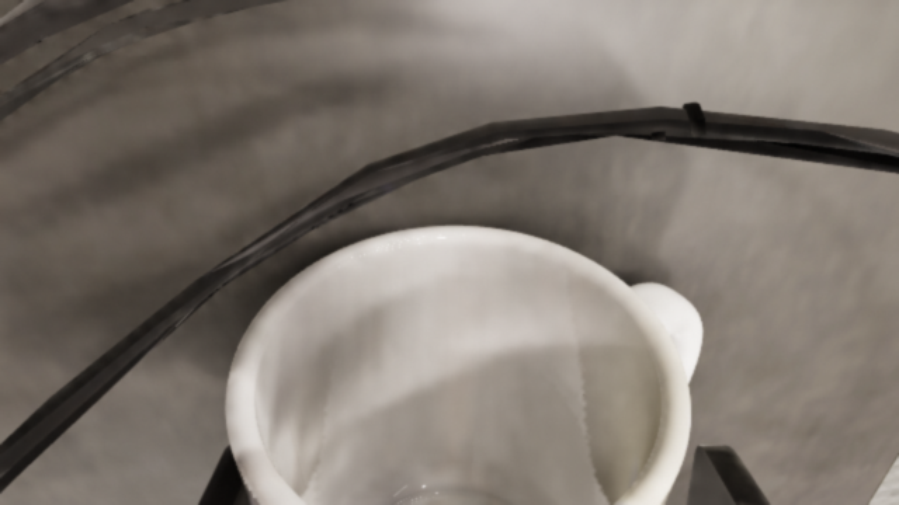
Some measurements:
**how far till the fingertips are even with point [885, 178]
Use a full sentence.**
The approach-axis offset between the TCP and point [885, 178] is 0.02 m.

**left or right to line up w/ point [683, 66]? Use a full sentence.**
To bring the tool in line with point [683, 66], nudge it right.

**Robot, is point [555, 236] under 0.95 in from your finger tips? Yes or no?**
No.

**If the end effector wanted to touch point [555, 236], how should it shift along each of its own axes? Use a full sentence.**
The fingertips will meet point [555, 236] after a gripper-frame move of 0.02 m right, 0.04 m up and 0.01 m forward.

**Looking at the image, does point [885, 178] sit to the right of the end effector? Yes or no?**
Yes.

